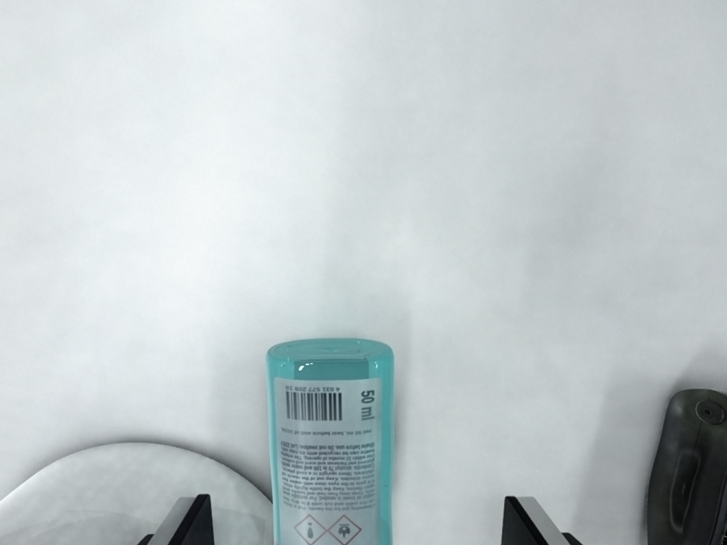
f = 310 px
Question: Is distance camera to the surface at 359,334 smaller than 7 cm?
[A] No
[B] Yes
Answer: A

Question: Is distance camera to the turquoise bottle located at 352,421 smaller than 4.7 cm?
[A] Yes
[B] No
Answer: B

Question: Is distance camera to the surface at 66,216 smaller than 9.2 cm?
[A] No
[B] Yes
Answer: A

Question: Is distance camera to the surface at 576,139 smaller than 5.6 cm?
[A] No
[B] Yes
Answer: A

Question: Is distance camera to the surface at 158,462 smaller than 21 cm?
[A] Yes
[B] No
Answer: A

